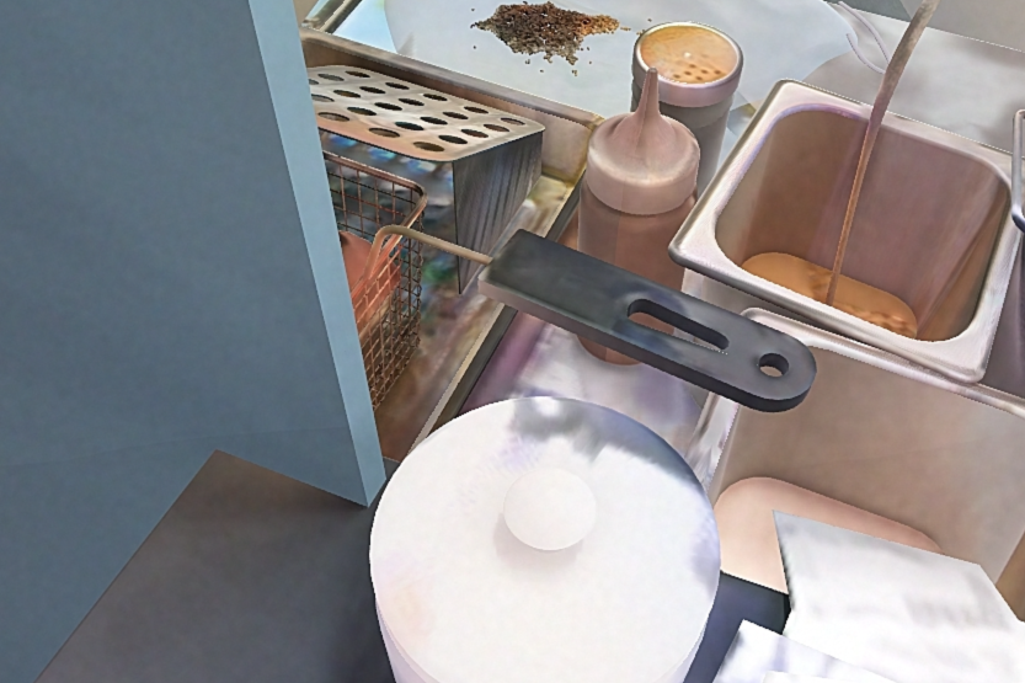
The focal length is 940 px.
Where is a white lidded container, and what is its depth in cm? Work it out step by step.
Position in the image: (615, 555)
Opposite edges: (378, 616), (720, 562)
Apparent span = sqrt((720 - 378)**2 + (616 - 562)**2) = 346 px
Physical span ~ 8.4 cm
Distance from the camera = focal length * physical span / apparent span = 940 * 8.4 / 346 = 22.8 cm
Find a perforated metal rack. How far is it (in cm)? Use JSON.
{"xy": [508, 163], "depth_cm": 61.8}
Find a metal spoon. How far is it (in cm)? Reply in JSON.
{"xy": [892, 69], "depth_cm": 53.0}
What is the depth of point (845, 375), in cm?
45.4
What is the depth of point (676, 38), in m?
0.57
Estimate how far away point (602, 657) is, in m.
0.21
